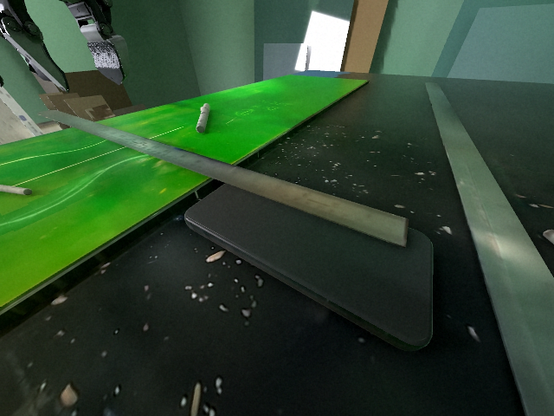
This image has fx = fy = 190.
**Question:** Give the depth of the black phone at [396, 299] relative to the camera.
**Answer:** approx. 9.6 cm

**Question:** Give the depth of the spot at [237, 291] relative to the camera.
**Answer:** approx. 11.1 cm

**Question:** Give the depth of the long ruler at [521, 332] relative to the camera.
**Answer:** approx. 9.3 cm

**Question:** Give the depth of the spot at [325, 173] relative to the camera.
**Answer:** approx. 20.9 cm

**Question:** Give the depth of the spot at [471, 334] relative to the camera.
**Answer:** approx. 9.4 cm

**Question:** Give the depth of the spot at [544, 393] relative to the camera.
**Answer:** approx. 7.7 cm

**Question:** Determine whether the spot at [245, 368] is positioned farther from the camera than the spot at [14, 205]. (yes/no)
**Answer:** no

